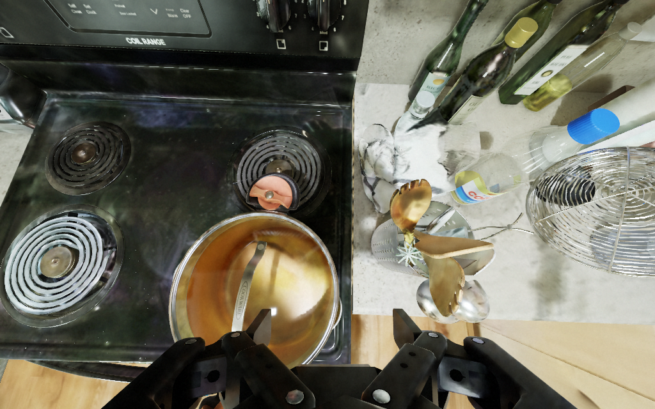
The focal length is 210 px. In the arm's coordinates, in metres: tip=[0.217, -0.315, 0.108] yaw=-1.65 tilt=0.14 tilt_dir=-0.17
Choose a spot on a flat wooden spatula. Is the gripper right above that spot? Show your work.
Flat wooden spatula: pixel (449, 243)
Where the gripper would land: (328, 290)
Offset right in the image ≈ 0.137 m
Offset up in the image ≈ 0.059 m
Image right, in the arm's axes = (cos(yaw), sin(yaw)) = (cos(-1.65), sin(-1.65)) = (-0.079, -0.997)
Image up, in the arm's axes = (-sin(yaw), cos(yaw)) = (0.997, -0.079)
Move = offset right × image right + offset up × image up = 0.137 × (-0.079, -0.997) + 0.059 × (0.997, -0.079) = (0.048, -0.141) m
New position = tip + move = (0.217, -0.315) + (0.048, -0.141) = (0.265, -0.456) m
Distance to move = √(0.048² + (-0.141)²) = 0.149 m
Lined up (within 0.02 m)? 0.149 ≥ 0.02, so no
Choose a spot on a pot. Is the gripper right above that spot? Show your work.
Pot: pixel (267, 185)
Where the gripper would land: (328, 290)
Offset right in the image ≈ -0.092 m
Offset up in the image ≈ 0.147 m
Image right, in the arm's axes = (cos(yaw), sin(yaw)) = (cos(-1.65), sin(-1.65)) = (-0.079, -0.997)
Image up, in the arm's axes = (-sin(yaw), cos(yaw)) = (0.997, -0.079)
Move = offset right × image right + offset up × image up = -0.092 × (-0.079, -0.997) + 0.147 × (0.997, -0.079) = (0.154, 0.080) m
New position = tip + move = (0.217, -0.315) + (0.154, 0.080) = (0.371, -0.235) m
Distance to move = √(0.154² + 0.080²) = 0.174 m
Lined up (within 0.02 m)? 0.174 ≥ 0.02, so no
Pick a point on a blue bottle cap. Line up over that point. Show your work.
Blue bottle cap: pixel (593, 129)
Where the gripper would land: (328, 290)
Offset right in the image ≈ 0.328 m
Offset up in the image ≈ 0.200 m
Image right, in the arm's axes = (cos(yaw), sin(yaw)) = (cos(-1.65), sin(-1.65)) = (-0.079, -0.997)
Image up, in the arm's axes = (-sin(yaw), cos(yaw)) = (0.997, -0.079)
Move = offset right × image right + offset up × image up = 0.328 × (-0.079, -0.997) + 0.200 × (0.997, -0.079) = (0.173, -0.343) m
New position = tip + move = (0.217, -0.315) + (0.173, -0.343) = (0.390, -0.658) m
Distance to move = √(0.173² + (-0.343)²) = 0.384 m
Already lined up (within 0.02 m)? 0.384 ≥ 0.02, so no
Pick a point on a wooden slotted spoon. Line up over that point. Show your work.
Wooden slotted spoon: pixel (405, 217)
Where the gripper would land: (328, 290)
Offset right in the image ≈ 0.113 m
Offset up in the image ≈ 0.101 m
Image right, in the arm's axes = (cos(yaw), sin(yaw)) = (cos(-1.65), sin(-1.65)) = (-0.079, -0.997)
Image up, in the arm's axes = (-sin(yaw), cos(yaw)) = (0.997, -0.079)
Move = offset right × image right + offset up × image up = 0.113 × (-0.079, -0.997) + 0.101 × (0.997, -0.079) = (0.092, -0.121) m
New position = tip + move = (0.217, -0.315) + (0.092, -0.121) = (0.309, -0.436) m
Distance to move = √(0.092² + (-0.121)²) = 0.152 m
Already lined up (within 0.02 m)? 0.152 ≥ 0.02, so no
